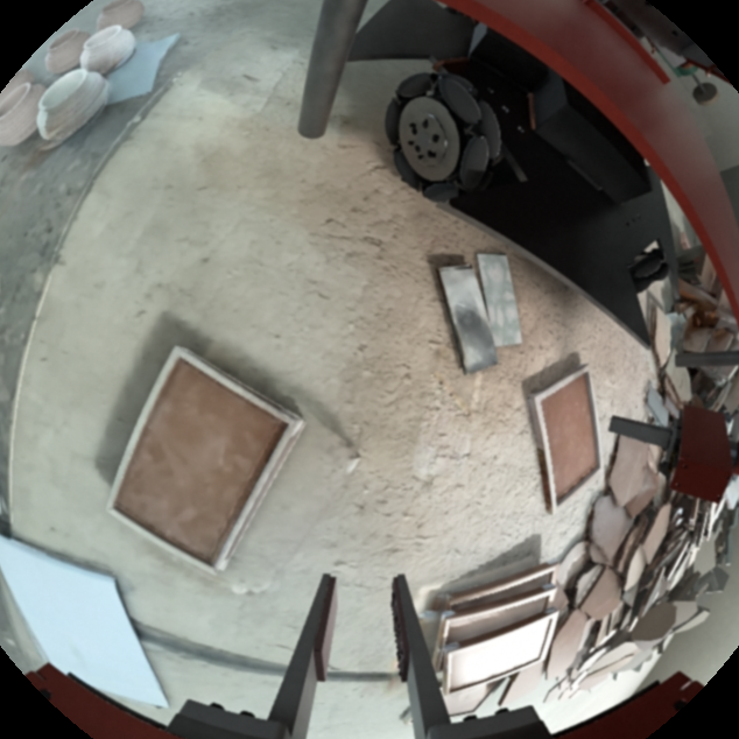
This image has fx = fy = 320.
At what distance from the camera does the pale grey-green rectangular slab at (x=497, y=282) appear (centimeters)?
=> The pale grey-green rectangular slab at (x=497, y=282) sits about 36 centimeters away.
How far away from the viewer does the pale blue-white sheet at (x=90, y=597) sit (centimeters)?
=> It's 21 centimeters away.
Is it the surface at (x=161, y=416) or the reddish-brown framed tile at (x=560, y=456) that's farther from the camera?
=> The reddish-brown framed tile at (x=560, y=456) is deeper.
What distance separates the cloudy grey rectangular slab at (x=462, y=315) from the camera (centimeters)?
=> Roughly 34 centimeters from the viewpoint.
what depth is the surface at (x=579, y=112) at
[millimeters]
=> Close to 187 millimeters.
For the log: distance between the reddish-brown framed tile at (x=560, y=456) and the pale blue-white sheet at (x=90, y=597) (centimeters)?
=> About 66 centimeters, straight-line.
